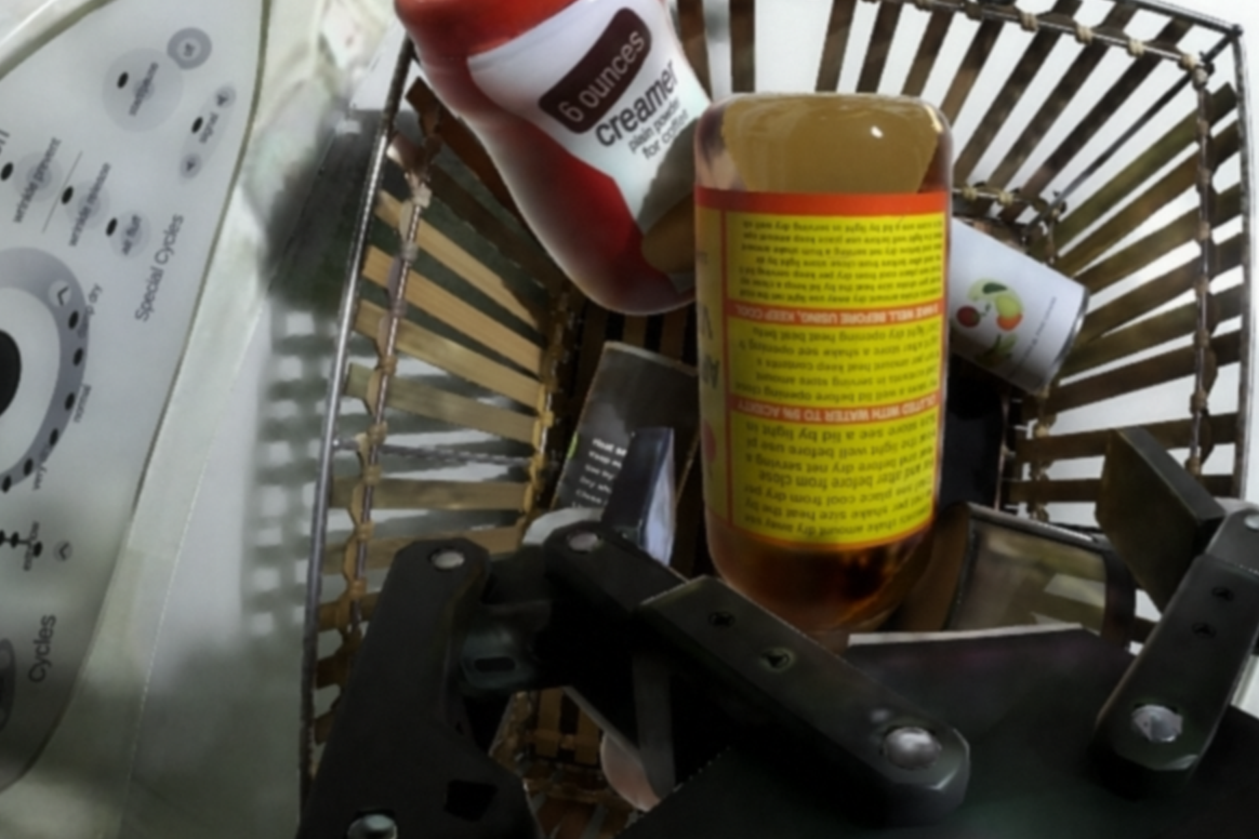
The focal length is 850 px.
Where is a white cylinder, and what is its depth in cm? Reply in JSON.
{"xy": [1042, 319], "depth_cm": 25.6}
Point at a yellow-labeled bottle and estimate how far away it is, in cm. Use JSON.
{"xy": [796, 229], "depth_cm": 19.8}
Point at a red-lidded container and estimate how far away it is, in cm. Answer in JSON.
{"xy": [633, 114], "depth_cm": 21.1}
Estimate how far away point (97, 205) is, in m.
0.233
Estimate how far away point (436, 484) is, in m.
0.244
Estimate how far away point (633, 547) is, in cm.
11.0
